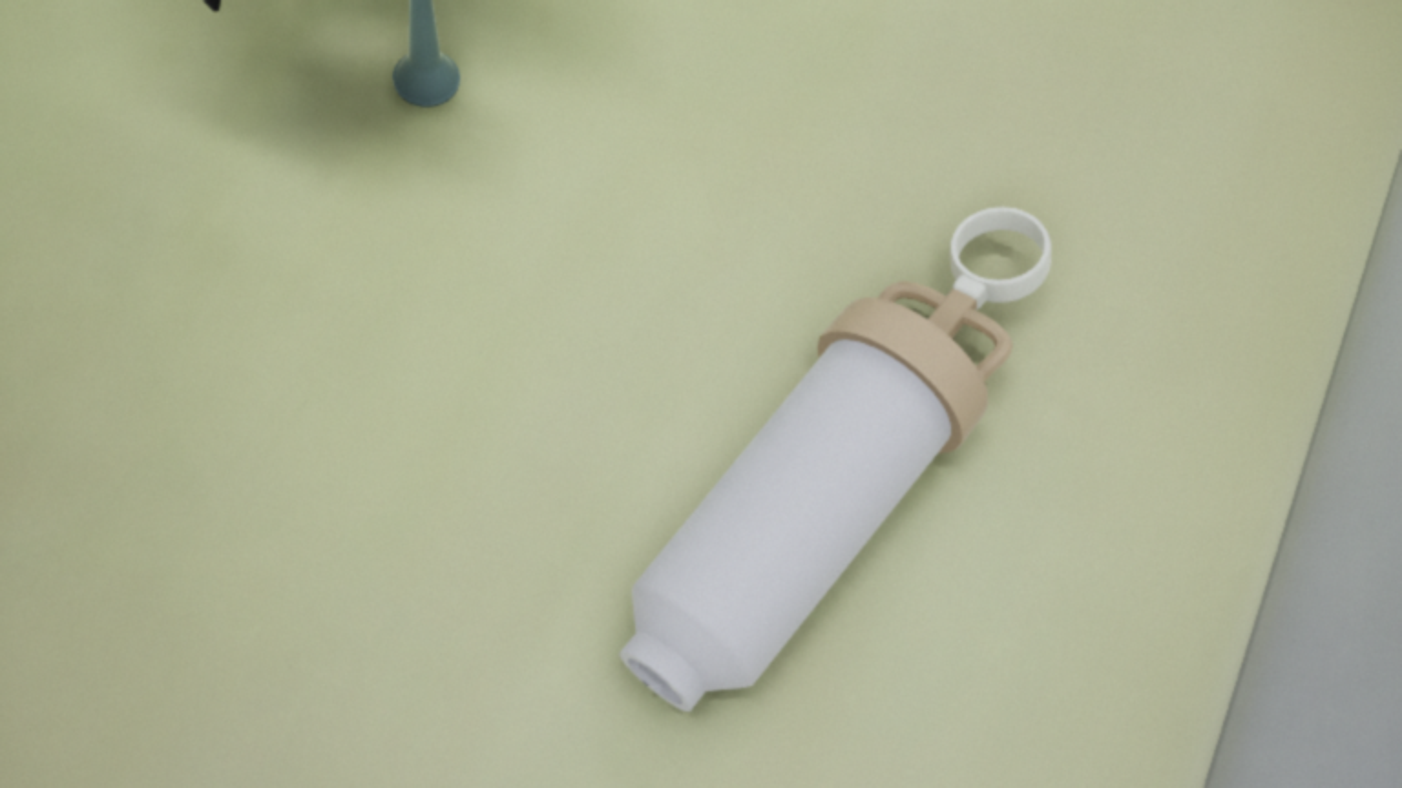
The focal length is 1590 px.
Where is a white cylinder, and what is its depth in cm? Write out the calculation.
Pixel: (707, 597)
Endpoints: (780, 406), (901, 497)
Apparent size = √((901 - 780)² + (497 - 406)²) = 151 px
Physical size ≈ 4.5 cm
Distance from the camera = focal length × physical size / apparent size = 1590 × 4.5 / 151 = 47.4 cm
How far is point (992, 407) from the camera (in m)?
0.526
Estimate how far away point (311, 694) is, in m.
0.464
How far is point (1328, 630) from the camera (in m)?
0.482
